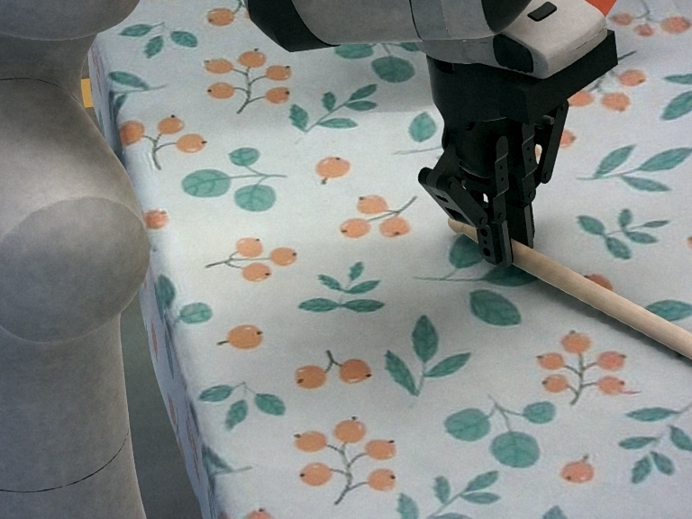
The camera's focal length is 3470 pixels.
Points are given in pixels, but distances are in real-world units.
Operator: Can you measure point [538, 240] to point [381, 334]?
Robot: 0.15 m.
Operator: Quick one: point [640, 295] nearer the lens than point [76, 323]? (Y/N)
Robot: N.
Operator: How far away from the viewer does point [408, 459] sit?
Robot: 2.22 m.
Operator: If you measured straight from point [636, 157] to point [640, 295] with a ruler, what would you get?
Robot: 0.16 m.
